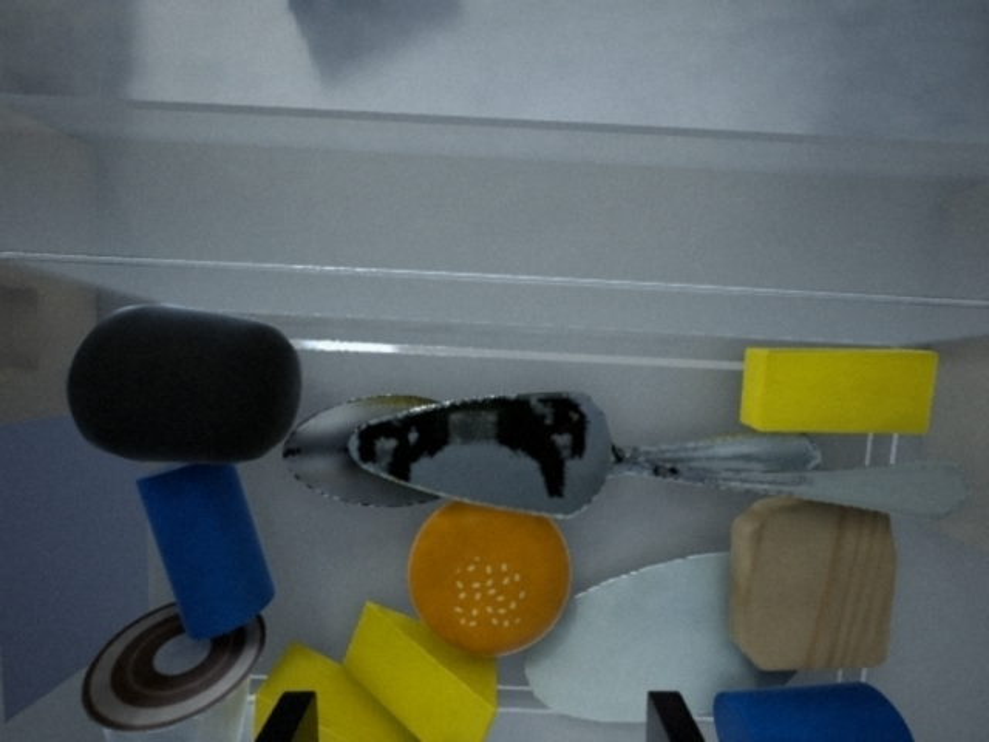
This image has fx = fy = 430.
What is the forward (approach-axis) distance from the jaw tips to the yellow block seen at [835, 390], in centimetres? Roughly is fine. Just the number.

5

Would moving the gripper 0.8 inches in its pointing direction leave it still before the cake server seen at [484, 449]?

Yes.

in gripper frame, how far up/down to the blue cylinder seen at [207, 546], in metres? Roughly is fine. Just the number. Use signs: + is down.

-0.02

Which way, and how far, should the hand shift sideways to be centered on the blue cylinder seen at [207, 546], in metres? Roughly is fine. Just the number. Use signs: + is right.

-0.09

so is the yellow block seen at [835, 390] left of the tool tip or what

No.

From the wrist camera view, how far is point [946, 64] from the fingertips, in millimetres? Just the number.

268

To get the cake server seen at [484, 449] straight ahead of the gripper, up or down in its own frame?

up

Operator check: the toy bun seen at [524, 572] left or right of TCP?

right

